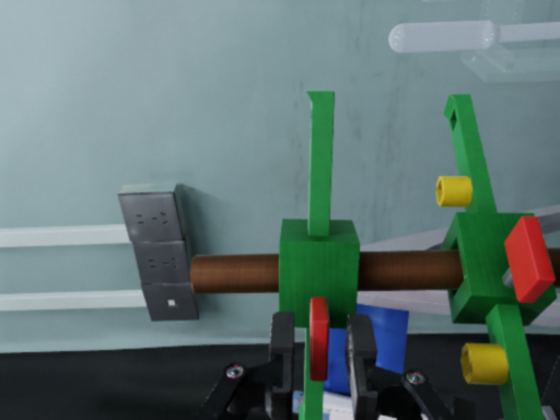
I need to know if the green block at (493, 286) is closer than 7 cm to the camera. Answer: No
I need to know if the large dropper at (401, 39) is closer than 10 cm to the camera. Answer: No
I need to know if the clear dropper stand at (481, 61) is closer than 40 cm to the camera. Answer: Yes
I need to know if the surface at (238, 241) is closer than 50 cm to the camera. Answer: No
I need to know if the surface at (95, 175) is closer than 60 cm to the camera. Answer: No
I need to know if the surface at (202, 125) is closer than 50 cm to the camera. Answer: No
